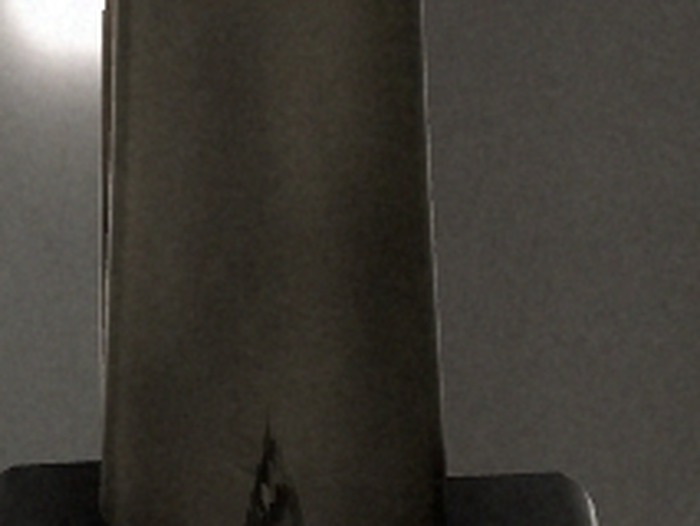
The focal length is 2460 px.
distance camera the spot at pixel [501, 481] 9.4 cm.
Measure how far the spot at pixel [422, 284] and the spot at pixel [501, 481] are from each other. 1.2 cm.
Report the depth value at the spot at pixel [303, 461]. 8.9 cm.
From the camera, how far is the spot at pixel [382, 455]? 8.9 cm.
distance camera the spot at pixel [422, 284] 8.5 cm.
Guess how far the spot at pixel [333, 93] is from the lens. 8.0 cm.
